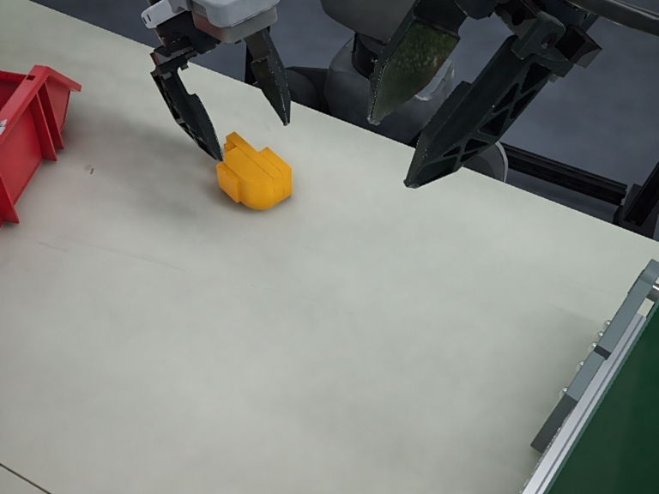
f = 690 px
(1) How far from the camera would you say the orange block at (x=256, y=178) is? In cm, please. Roughly is fine.
Solution: 53
(2) How far from the camera would you say the spot at (x=308, y=87) is? In cm, please. Roughly is fine.
Solution: 82
(3) How far from the camera would you say the spot at (x=86, y=337) is? In cm, please. Roughly is fine.
Solution: 47
(4) How far from the camera would you say the spot at (x=510, y=155) is? In cm, please. Roughly is fine.
Solution: 168
(5) How far from the camera would you say the spot at (x=3, y=48) is? In cm, please. Roughly is fine.
Solution: 67
(6) How far from the camera would you say the spot at (x=320, y=51) is? In cm, please. Roughly is fine.
Solution: 207
(7) Is the separation between the spot at (x=198, y=472) and the camera under 50 cm?
Solution: Yes
(8) The spot at (x=320, y=51) is how far from the orange block at (x=256, y=178)? In cm, please. Roughly is fine.
Solution: 162
